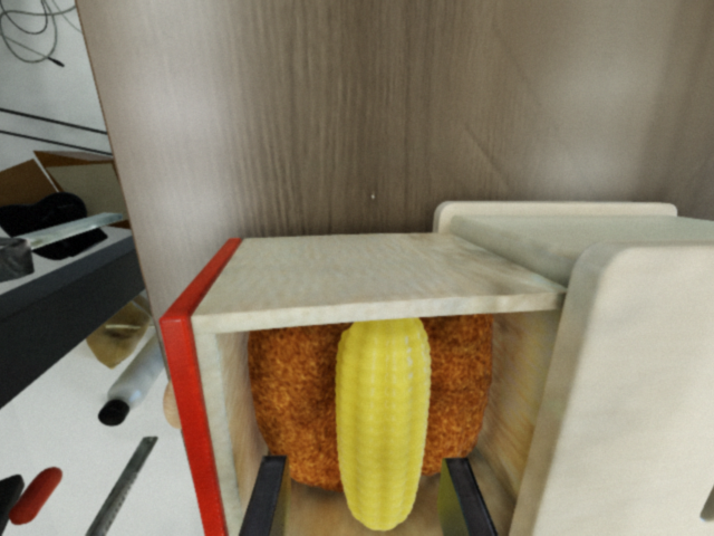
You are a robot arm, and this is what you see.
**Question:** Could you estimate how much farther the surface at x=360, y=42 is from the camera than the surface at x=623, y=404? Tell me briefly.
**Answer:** Roughly 5.8 cm.

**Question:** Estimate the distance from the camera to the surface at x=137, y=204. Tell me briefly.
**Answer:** Maybe 15.7 cm.

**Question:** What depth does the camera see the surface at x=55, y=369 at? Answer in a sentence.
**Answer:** It's roughly 87.8 cm from the lens.

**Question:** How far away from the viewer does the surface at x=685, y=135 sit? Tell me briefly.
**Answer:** 19.5 cm from the camera.

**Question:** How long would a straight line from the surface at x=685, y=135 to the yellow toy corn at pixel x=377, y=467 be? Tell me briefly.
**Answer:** About 25.1 cm, straight-line.

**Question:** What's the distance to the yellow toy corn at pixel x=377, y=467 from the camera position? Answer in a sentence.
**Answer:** I'd estimate 11.0 cm.

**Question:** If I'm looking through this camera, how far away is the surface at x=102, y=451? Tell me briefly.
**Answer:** Maybe 98.3 cm.

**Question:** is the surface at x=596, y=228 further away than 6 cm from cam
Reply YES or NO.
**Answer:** YES.

